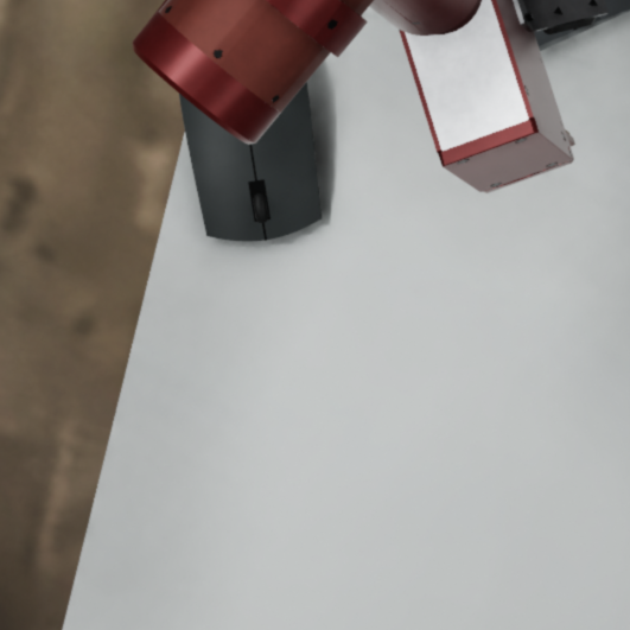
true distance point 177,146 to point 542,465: 0.87 m
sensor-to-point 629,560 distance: 1.57 m
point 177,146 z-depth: 2.40 m
